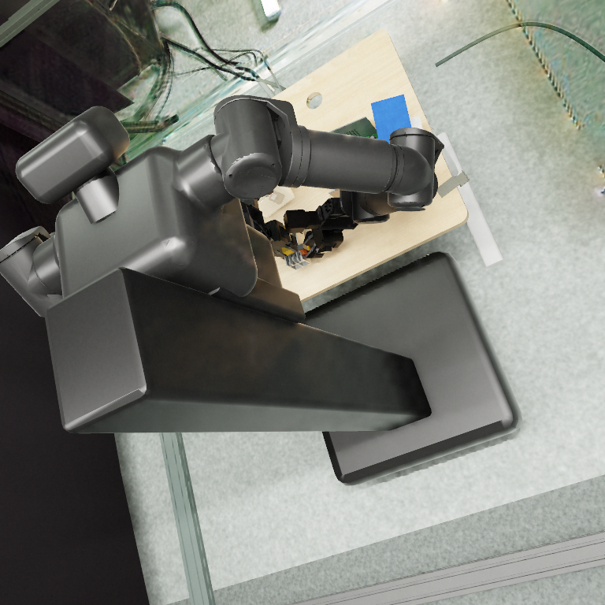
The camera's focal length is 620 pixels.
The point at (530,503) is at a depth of 1.80m.
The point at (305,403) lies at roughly 1.08m from the camera.
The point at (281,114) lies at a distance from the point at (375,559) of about 1.56m.
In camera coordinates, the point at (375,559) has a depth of 1.98m.
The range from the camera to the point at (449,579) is 1.83m.
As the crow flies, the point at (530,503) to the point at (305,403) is 1.06m.
